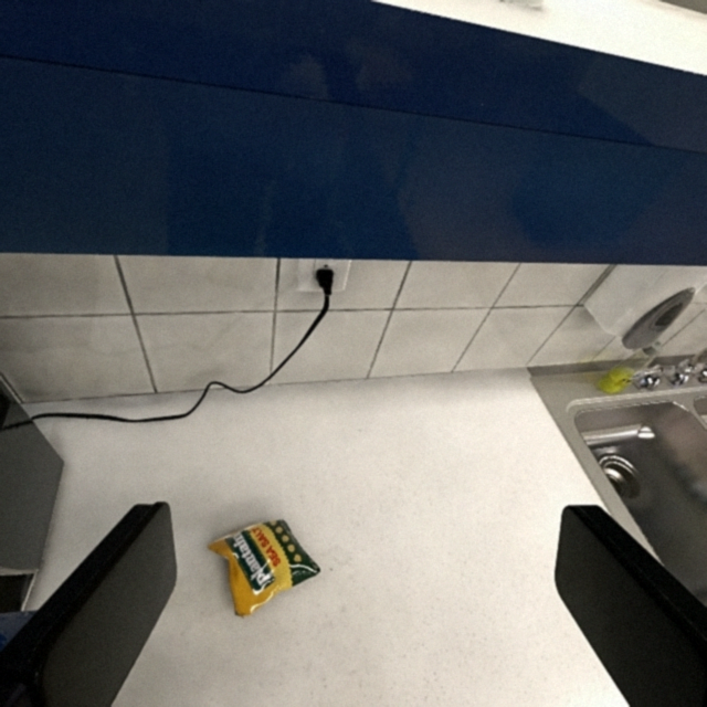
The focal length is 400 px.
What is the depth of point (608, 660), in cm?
7.2
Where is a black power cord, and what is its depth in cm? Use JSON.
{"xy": [33, 418], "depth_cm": 56.7}
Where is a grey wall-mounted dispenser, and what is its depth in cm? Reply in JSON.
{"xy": [647, 335], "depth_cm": 74.2}
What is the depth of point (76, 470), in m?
0.620
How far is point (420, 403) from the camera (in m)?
0.835
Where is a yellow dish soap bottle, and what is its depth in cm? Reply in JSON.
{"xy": [620, 372], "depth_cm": 90.8}
